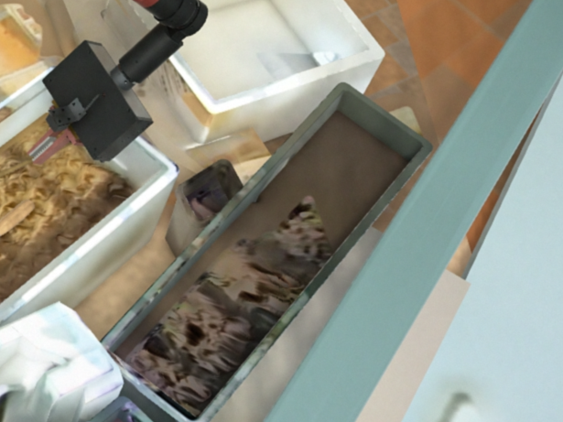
From where the picture was taken, the scraper knife located at [21, 214] is about two hundred thirty-nine centimetres away.
The spot at pixel [103, 53] has a depth from the camera of two hundred thirty-six centimetres.
The spot at pixel [110, 401] lies at roughly two hundred seventeen centimetres from the camera.
The camera is separated from the spot at pixel [518, 157] by two hundred ninety-one centimetres.
The camera is separated from the spot at pixel [6, 192] by two hundred forty-two centimetres.
